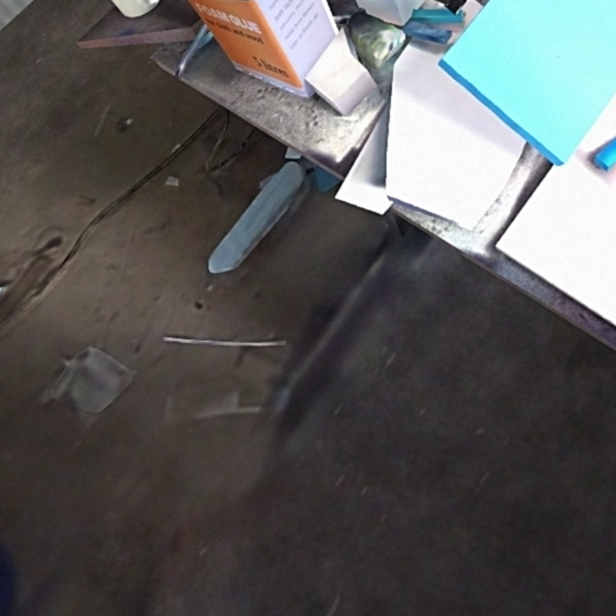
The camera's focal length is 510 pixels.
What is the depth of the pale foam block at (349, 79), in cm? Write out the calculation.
Actual size ≈ 9.0 cm
Edges: (323, 53), (366, 97)
Apparent size = sqrt((366 - 323)^2 + (97 - 53)^2) = 62 px
Distance = focal length * actual size / apparent size = 510 * 9.0 / 62 = 74.0 cm
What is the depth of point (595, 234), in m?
0.572
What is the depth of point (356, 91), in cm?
72.2
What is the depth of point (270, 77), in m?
0.779
